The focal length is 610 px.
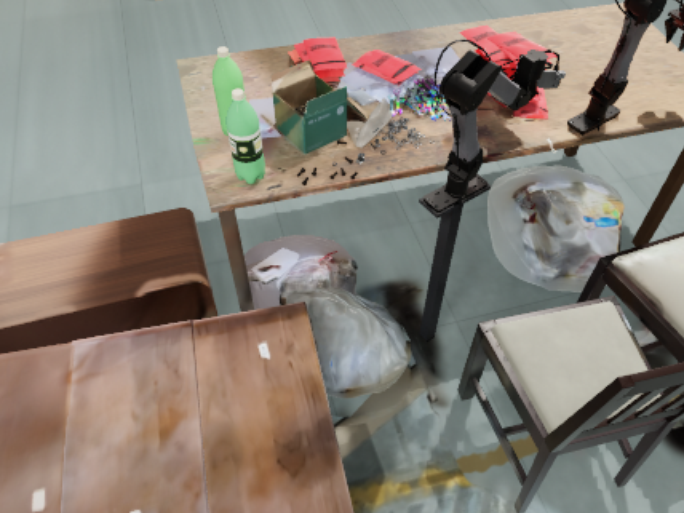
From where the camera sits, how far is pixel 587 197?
239.3 centimetres

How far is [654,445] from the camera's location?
1.720 metres

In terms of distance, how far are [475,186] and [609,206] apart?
0.930 meters

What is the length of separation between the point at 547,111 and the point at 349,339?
1.014 metres

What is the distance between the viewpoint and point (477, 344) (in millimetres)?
1885

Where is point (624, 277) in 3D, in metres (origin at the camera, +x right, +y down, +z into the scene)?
(0.932, 0.068, 1.957)

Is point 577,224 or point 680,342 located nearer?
point 680,342

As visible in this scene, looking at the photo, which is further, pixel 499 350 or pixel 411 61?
pixel 411 61

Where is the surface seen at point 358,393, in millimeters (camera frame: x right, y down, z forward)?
(57, 471, 2066)

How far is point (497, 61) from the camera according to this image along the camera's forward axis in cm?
200.3

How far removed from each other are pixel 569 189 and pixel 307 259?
1.096 m

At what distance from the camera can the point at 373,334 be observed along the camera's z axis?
2.063 metres

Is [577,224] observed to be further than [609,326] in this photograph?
Yes

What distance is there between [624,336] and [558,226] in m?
0.680

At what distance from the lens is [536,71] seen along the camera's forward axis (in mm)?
1609

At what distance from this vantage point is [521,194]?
233.1 cm

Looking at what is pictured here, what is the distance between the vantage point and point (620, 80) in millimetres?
1859
